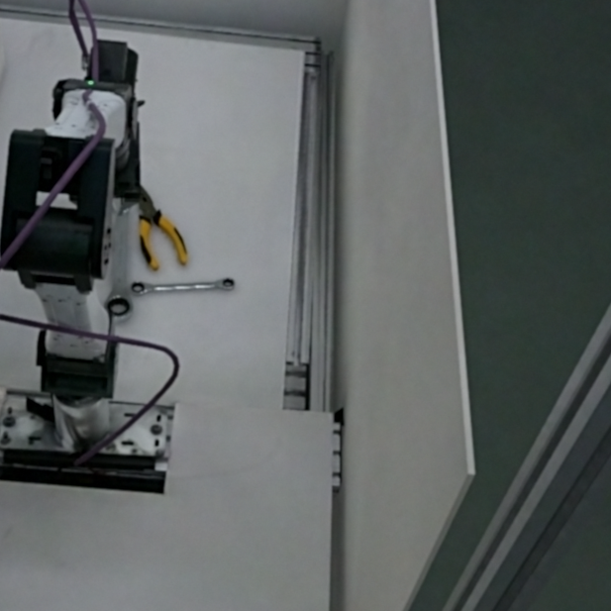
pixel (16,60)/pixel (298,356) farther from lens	pixel (16,60)
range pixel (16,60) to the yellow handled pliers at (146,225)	0.41 m
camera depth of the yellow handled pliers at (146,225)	1.52 m
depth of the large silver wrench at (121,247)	1.50 m
